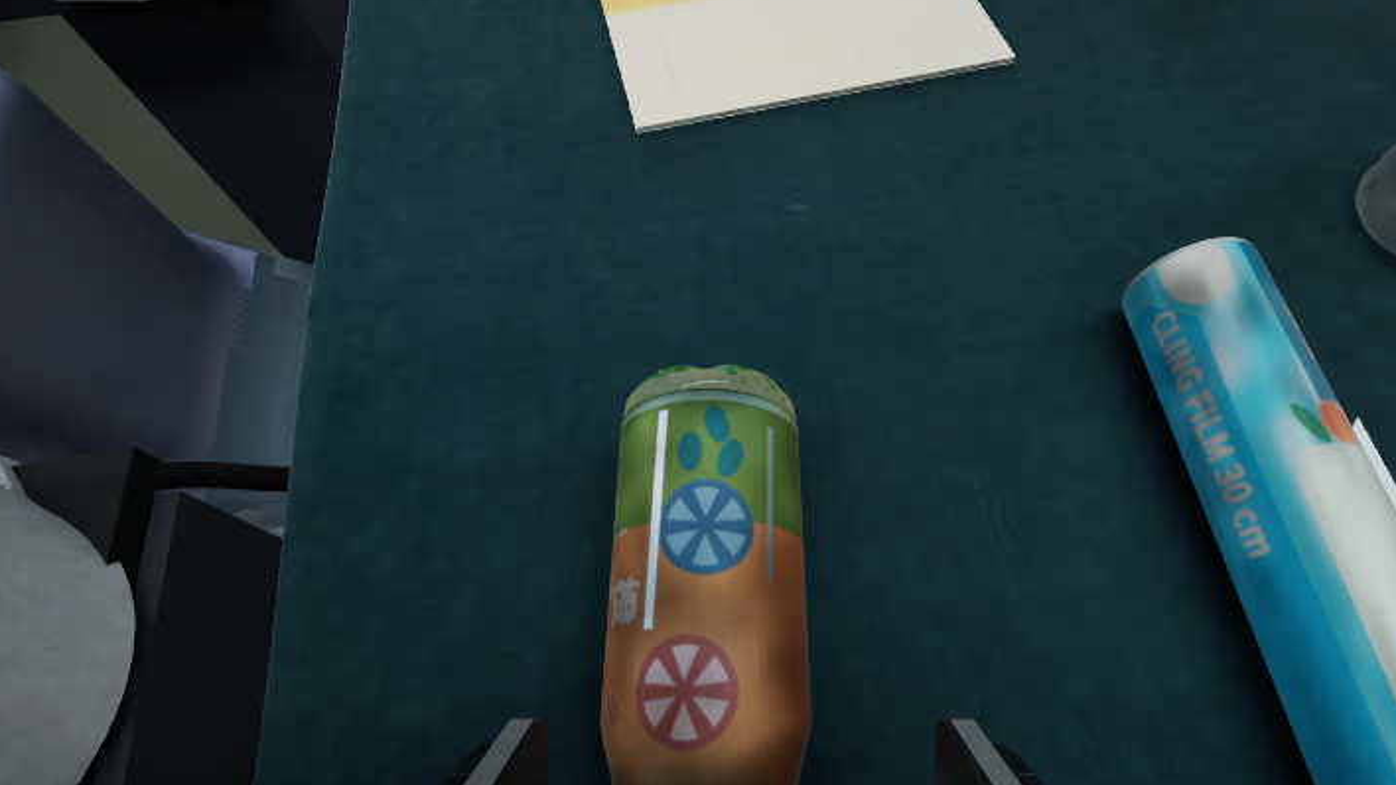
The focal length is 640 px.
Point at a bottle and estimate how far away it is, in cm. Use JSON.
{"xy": [697, 454], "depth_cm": 18.7}
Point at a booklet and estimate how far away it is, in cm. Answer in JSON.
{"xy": [856, 16], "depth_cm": 36.7}
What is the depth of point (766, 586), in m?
0.177
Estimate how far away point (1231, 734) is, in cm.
21.2
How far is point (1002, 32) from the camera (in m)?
0.365
